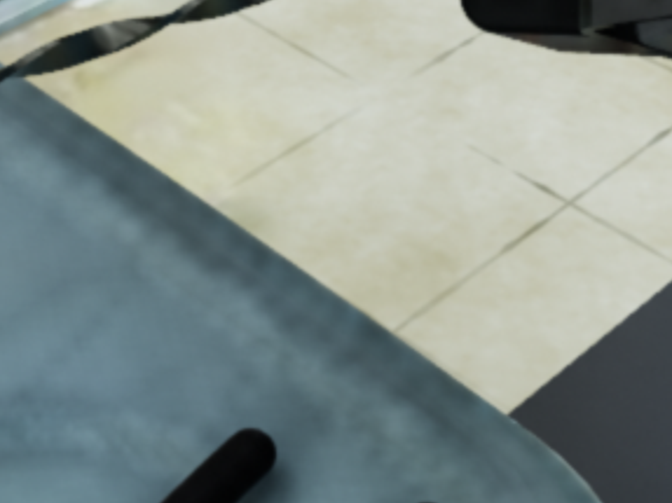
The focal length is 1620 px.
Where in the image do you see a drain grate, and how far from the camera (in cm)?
(33,1), 215.1 cm

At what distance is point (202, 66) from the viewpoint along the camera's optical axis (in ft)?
6.779

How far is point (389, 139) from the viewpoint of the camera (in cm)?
195.4

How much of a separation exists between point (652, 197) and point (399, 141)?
30.8 cm

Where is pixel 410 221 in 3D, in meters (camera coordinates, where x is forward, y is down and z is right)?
(1.841, -0.034, 0.085)

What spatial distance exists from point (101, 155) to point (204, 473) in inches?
3.52

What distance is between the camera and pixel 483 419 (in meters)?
0.256

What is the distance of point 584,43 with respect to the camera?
0.853 ft

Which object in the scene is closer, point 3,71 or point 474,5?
point 3,71

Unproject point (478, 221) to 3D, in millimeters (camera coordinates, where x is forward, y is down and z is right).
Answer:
(1840, -34, 162)

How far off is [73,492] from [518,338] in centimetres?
146.8

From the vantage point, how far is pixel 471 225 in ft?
6.018

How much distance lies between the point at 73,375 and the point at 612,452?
0.853 meters

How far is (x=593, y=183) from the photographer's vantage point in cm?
189.1

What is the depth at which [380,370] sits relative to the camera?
0.862ft

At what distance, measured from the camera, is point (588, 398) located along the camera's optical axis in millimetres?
1115

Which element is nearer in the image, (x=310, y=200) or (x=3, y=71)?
(x=3, y=71)
